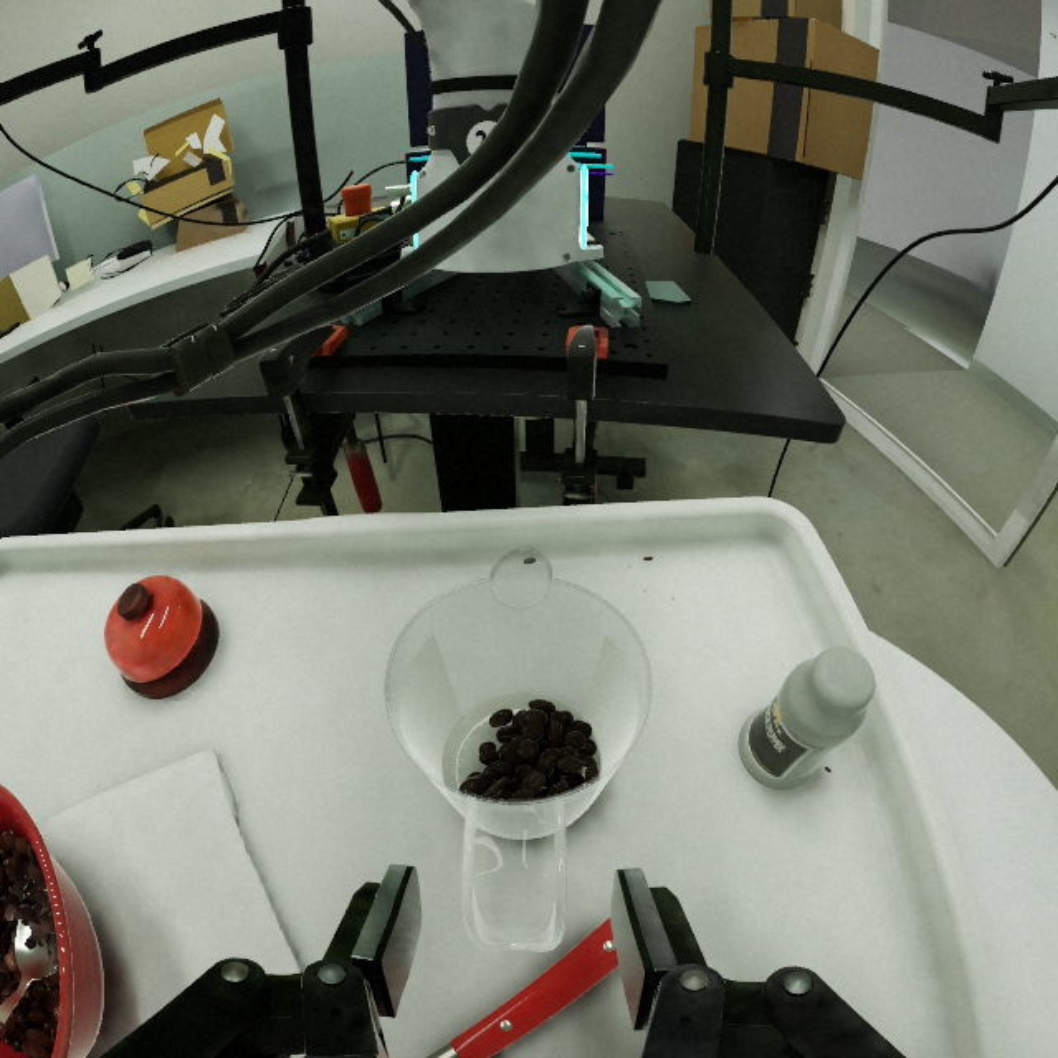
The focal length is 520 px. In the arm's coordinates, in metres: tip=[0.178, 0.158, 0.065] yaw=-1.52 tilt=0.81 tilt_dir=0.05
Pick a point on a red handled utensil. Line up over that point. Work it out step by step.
Red handled utensil: at (531, 1002)
Where the gripper would land: (516, 894)
Gap right in the picture ≈ 0.004 m
Gap up in the picture ≈ -0.038 m
Picture right, in the arm's axes = (cos(yaw), sin(yaw)) = (cos(-1.52), sin(-1.52)) = (0.051, -0.999)
Picture up, in the arm's axes = (-sin(yaw), cos(yaw)) = (0.999, 0.051)
Move = gap right * picture right + gap up * picture up = 0.004 * (0.051, -0.999) + (-0.038) * (0.999, 0.051) = (-0.038, -0.006) m
Target = tip + move = (0.178, 0.158) + (-0.038, -0.006) = (0.140, 0.152) m
Length of the move = sqrt((-0.038)^2 + (-0.006)^2) = 0.038 m
Lined up before the move (within 0.02 m)? 0.038 >= 0.02, so no
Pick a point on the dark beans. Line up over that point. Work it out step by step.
Dark beans: at (516, 757)
Where the gripper would land: (516, 894)
Gap right in the picture ≈ -0.002 m
Gap up in the picture ≈ 0.064 m
Picture right, in the arm's axes = (cos(yaw), sin(yaw)) = (cos(-1.52), sin(-1.52)) = (0.051, -0.999)
Picture up, in the arm's axes = (-sin(yaw), cos(yaw)) = (0.999, 0.051)
Move = gap right * picture right + gap up * picture up = -0.002 * (0.051, -0.999) + 0.064 * (0.999, 0.051) = (0.064, 0.005) m
Target = tip + move = (0.178, 0.158) + (0.064, 0.005) = (0.242, 0.163) m
Length of the move = sqrt(0.064^2 + 0.005^2) = 0.064 m
Lined up before the move (within 0.02 m)? 0.064 >= 0.02, so no
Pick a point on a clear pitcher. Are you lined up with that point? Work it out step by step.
Clear pitcher: at (437, 714)
Where the gripper would land: (516, 894)
Gap right in the picture ≈ -0.034 m
Gap up in the picture ≈ 0.076 m
Picture right, in the arm's axes = (cos(yaw), sin(yaw)) = (cos(-1.52), sin(-1.52)) = (0.051, -0.999)
Picture up, in the arm's axes = (-sin(yaw), cos(yaw)) = (0.999, 0.051)
Move = gap right * picture right + gap up * picture up = -0.034 * (0.051, -0.999) + 0.076 * (0.999, 0.051) = (0.074, 0.038) m
Target = tip + move = (0.178, 0.158) + (0.074, 0.038) = (0.252, 0.196) m
Length of the move = sqrt(0.074^2 + 0.038^2) = 0.083 m
Lined up (within 0.02 m)? 0.083 >= 0.02, so no
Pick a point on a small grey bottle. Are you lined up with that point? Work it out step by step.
Small grey bottle: at (786, 731)
Where the gripper would land: (516, 894)
Gap right in the picture ≈ 0.106 m
Gap up in the picture ≈ 0.057 m
Picture right, in the arm's axes = (cos(yaw), sin(yaw)) = (cos(-1.52), sin(-1.52)) = (0.051, -0.999)
Picture up, in the arm's axes = (-sin(yaw), cos(yaw)) = (0.999, 0.051)
Move = gap right * picture right + gap up * picture up = 0.106 * (0.051, -0.999) + 0.057 * (0.999, 0.051) = (0.062, -0.103) m
Target = tip + move = (0.178, 0.158) + (0.062, -0.103) = (0.240, 0.055) m
Length of the move = sqrt(0.062^2 + (-0.103)^2) = 0.120 m
Lined up (within 0.02 m)? 0.120 >= 0.02, so no
